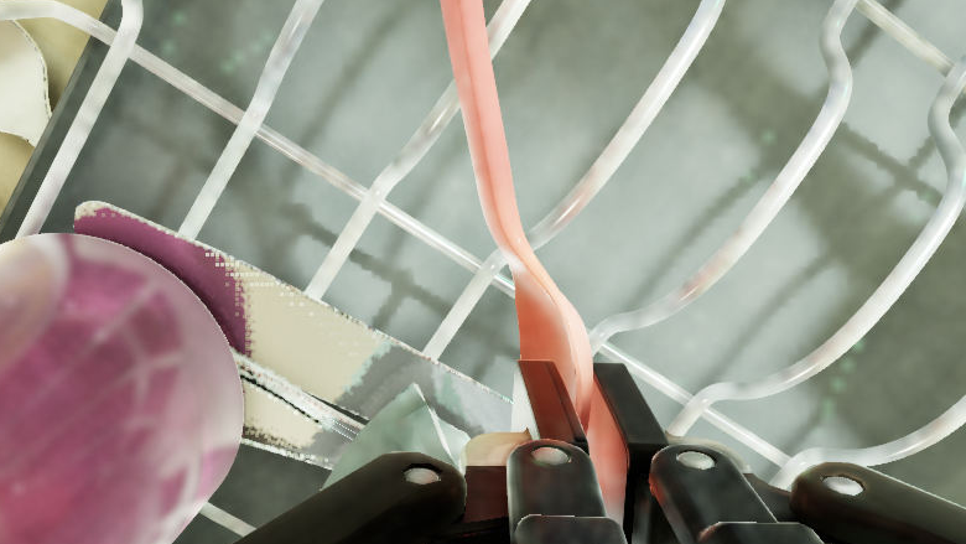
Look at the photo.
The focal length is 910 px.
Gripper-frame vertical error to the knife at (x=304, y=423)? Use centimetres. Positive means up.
-2.0
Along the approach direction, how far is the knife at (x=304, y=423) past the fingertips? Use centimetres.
3.3
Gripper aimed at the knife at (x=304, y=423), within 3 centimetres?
nope
